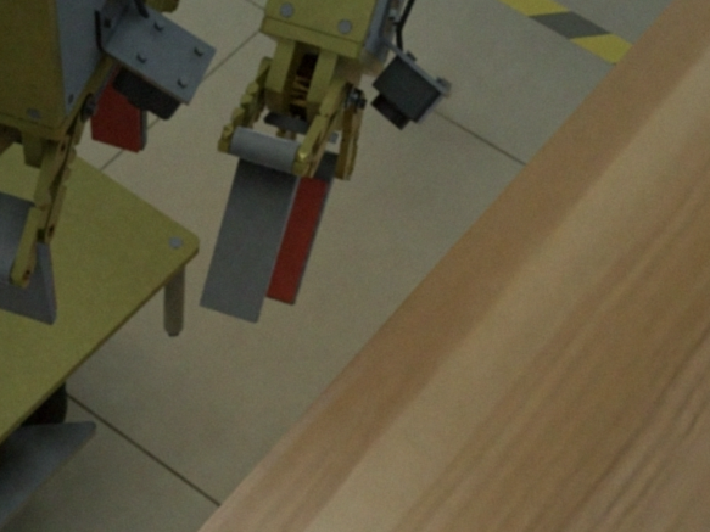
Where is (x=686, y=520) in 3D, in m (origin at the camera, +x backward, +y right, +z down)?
(-0.716, 0.160, 0.123)

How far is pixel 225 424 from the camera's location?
156.1 cm

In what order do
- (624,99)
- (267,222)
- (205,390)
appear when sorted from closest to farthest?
(267,222) → (624,99) → (205,390)

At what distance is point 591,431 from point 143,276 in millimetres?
646

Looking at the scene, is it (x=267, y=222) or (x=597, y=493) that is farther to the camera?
(x=597, y=493)

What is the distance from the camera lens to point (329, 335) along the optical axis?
1.644 m

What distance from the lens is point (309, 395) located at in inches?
62.80

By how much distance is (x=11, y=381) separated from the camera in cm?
122.5

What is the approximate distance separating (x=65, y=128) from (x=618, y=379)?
0.374 meters

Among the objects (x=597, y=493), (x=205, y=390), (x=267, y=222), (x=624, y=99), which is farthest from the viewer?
(x=205, y=390)

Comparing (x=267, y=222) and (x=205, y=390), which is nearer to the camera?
(x=267, y=222)

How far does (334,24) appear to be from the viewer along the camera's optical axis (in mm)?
558

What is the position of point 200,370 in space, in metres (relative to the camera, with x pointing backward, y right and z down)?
(-1.597, -0.168, 0.114)

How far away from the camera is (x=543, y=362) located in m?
0.761

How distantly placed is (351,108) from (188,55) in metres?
0.124

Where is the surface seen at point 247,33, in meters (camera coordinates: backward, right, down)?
(-1.907, -0.138, -0.299)

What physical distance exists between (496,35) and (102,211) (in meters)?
0.781

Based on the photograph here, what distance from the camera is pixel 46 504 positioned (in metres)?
1.481

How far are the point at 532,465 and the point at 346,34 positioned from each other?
0.265 meters

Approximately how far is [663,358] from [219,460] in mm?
835

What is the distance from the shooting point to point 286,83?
56.9cm

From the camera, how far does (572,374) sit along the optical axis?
75.9 centimetres
